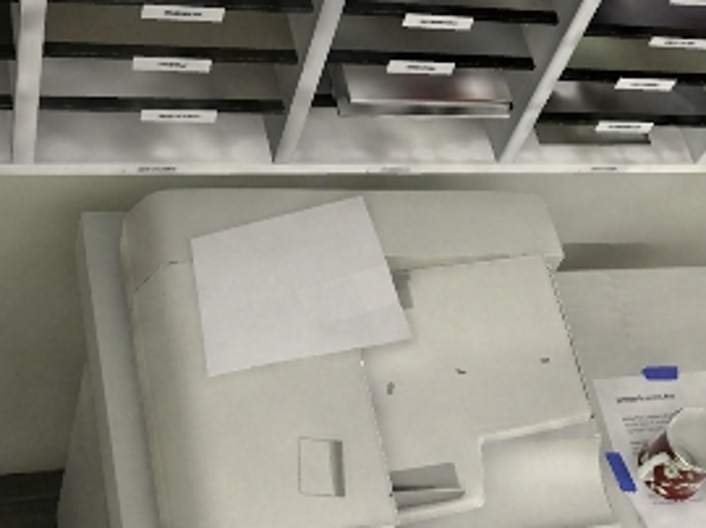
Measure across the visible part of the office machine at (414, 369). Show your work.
True size ≈ 52.0 cm
Endpoints: (144, 408), (575, 346)
Size in the image = √((575 − 144)² + (408 − 346)²) = 435 px
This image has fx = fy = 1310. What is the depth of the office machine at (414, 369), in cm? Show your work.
Distance = focal length × true size / size in the image = 1310 × 52.0 / 435 = 156.6 cm
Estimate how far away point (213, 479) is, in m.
1.37
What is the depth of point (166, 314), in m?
1.47
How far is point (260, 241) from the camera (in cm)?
154.1
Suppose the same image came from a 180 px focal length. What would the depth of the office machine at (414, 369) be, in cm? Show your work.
Distance = focal length × true size / size in the image = 180 × 52.0 / 435 = 21.5 cm
